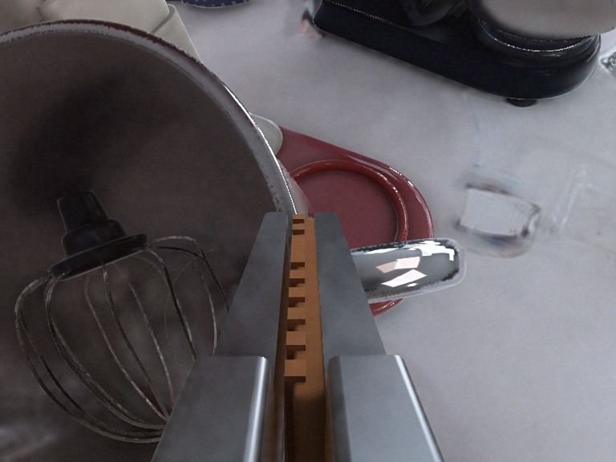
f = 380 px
What's the depth of the point at x=363, y=164 in this frame?
=> About 32.6 centimetres.
how far away is the point at x=516, y=70 from the camera in this shot
=> About 35.6 centimetres from the camera.
From the camera, how far is the point at x=347, y=194?
=> About 31.3 centimetres from the camera.
distance camera the point at x=390, y=42
=> It's roughly 41.4 centimetres from the lens.
